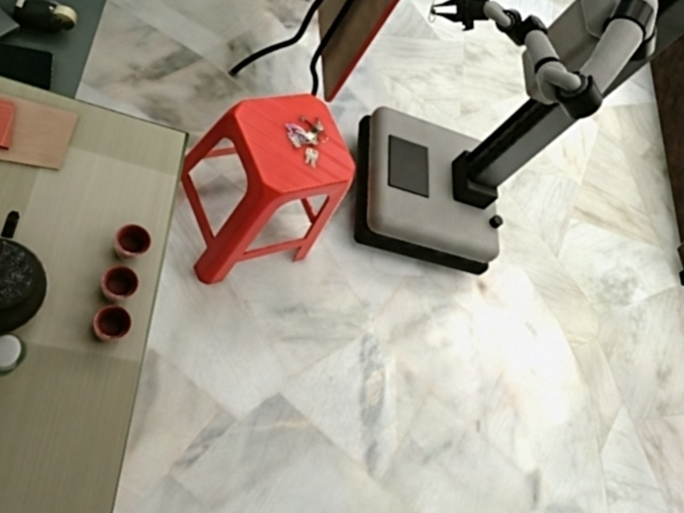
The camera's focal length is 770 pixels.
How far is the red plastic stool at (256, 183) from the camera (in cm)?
214.5
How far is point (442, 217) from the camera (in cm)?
245.8
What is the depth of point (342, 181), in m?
2.006
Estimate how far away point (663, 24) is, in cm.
193.1
